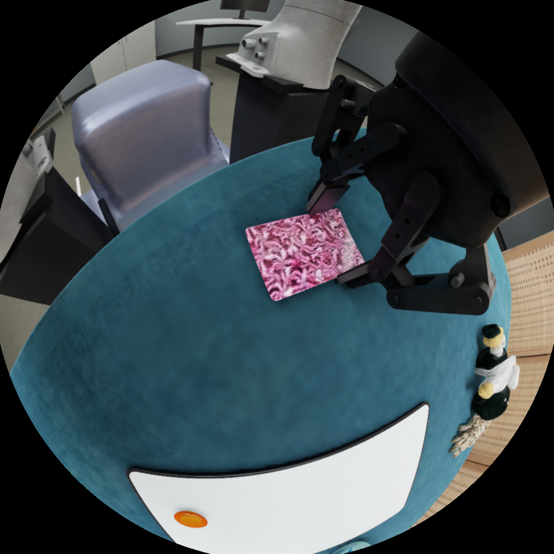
1. Compute the depth of the playing card at (293,270) in camera coordinates. In inches, please.
5.4
2. Compute the depth of the whiteboard at (318,483) in camera coordinates. In inches, please.
3.8
3. Compute the depth of the spot at pixel (186,335) in camera coordinates. In inches, please.
4.4
4. Compute the depth of the spot at pixel (166,288) in camera coordinates. In inches, please.
4.5
